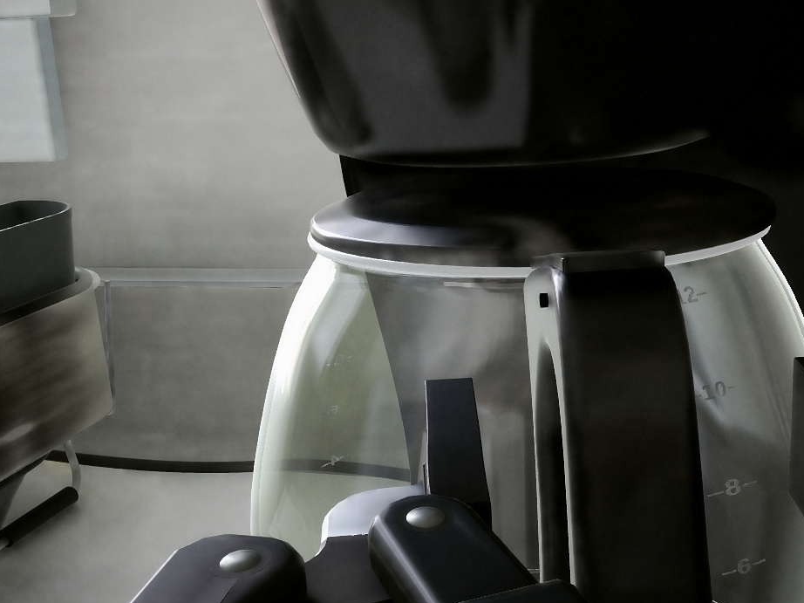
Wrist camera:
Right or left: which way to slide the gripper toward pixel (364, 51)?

left

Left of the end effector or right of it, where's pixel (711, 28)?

right

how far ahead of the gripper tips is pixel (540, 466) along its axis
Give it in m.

0.045 metres

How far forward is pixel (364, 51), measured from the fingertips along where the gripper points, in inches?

3.2 inches

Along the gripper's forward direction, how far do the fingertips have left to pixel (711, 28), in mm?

77 millimetres

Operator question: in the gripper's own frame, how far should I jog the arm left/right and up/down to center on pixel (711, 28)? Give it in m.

0.028 metres right and 0.050 metres up

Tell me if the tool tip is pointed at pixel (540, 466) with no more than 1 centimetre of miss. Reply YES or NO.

NO

